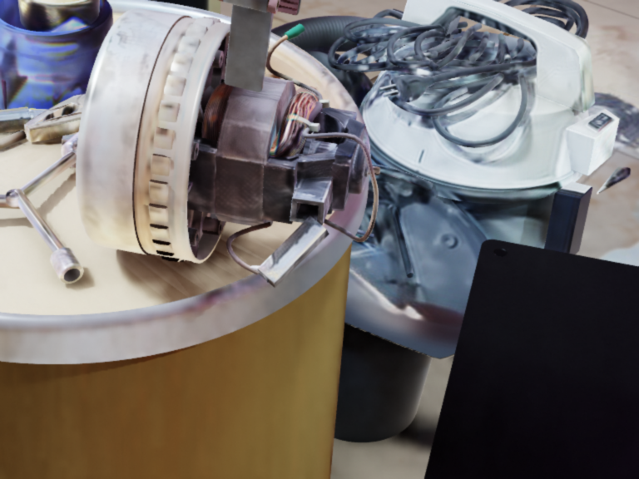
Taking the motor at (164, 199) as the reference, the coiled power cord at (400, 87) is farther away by 0.7m.
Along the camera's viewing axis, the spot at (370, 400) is 1.5m out.
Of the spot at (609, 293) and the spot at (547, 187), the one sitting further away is the spot at (547, 187).
